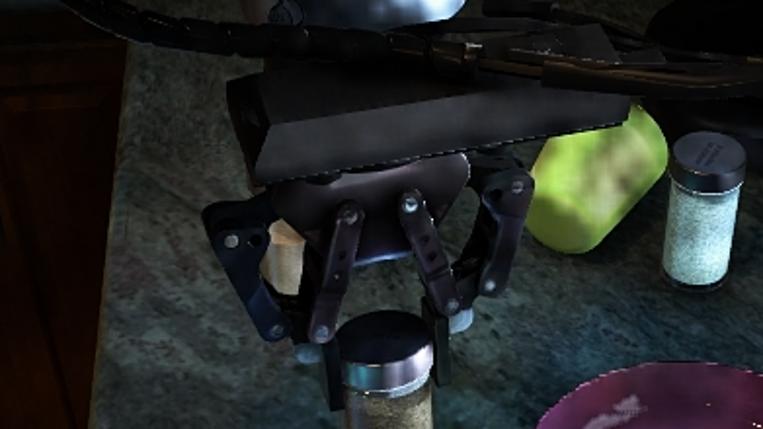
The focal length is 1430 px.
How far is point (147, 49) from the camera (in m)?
1.094
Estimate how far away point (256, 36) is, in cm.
46.9
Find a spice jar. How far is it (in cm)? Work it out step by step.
Location: (695, 256)
Endpoints: (663, 230), (735, 239)
Span in pixels = √((735 − 663)² + (239 − 230)²) = 73 px
True span ≈ 4.3 cm
Distance = focal length × true span / span in pixels = 1430 × 4.3 / 73 = 84.2 cm
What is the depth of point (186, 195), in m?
0.956
